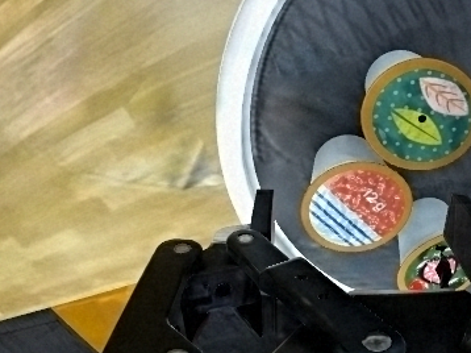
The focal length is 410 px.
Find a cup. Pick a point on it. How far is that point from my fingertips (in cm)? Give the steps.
Where the fingertips would meet: pixel (360, 204), depth ≈ 17.5 cm
Cup: pixel (346, 169), depth ≈ 17.0 cm
Forward = object depth − fingertip depth = 17.0 − 17.5 = -0.5 cm
Right of the fingertips ≈ -0.7 cm
Down from the fingertips ≈ -1.5 cm
Distance = √(forward² + right² + down²) = √((-0.5)² + (-0.7)² + (-1.5)²) = 1.7 cm
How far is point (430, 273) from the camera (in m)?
0.209
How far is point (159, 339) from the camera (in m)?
0.082
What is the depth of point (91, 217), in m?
0.483
